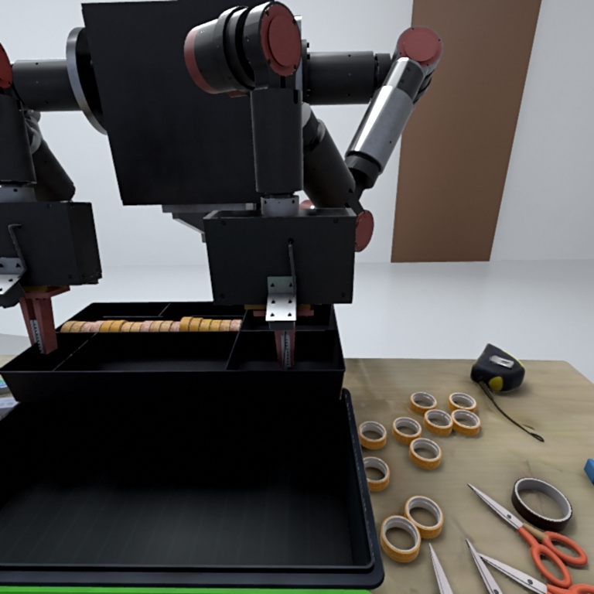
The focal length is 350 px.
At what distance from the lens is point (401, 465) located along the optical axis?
15.83 inches

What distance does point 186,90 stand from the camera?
568mm

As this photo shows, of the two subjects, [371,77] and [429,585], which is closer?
[429,585]

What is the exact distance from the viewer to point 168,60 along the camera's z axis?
55.3 centimetres

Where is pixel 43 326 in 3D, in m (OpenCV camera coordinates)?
(-0.289, 0.033, 0.401)

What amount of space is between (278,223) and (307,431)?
0.824 feet

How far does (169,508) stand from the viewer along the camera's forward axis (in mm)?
356

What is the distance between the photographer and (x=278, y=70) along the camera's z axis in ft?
0.925

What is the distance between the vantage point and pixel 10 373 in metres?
0.352

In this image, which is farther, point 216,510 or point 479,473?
point 479,473

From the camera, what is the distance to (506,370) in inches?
19.89

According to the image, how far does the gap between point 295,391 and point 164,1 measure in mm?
596

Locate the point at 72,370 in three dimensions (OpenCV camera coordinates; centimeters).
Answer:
(-24.3, 7.9, 38.0)

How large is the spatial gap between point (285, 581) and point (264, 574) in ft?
0.047

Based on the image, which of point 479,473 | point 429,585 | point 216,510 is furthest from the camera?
point 479,473

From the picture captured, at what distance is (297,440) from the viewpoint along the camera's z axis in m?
0.426

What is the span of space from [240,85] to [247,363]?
289mm

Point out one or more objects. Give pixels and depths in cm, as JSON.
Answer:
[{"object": "dark brown tape roll", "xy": [545, 489], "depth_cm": 36.3}, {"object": "orange scissors", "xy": [527, 535], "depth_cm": 31.9}, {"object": "orange tape roll", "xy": [407, 421], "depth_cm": 45.3}]
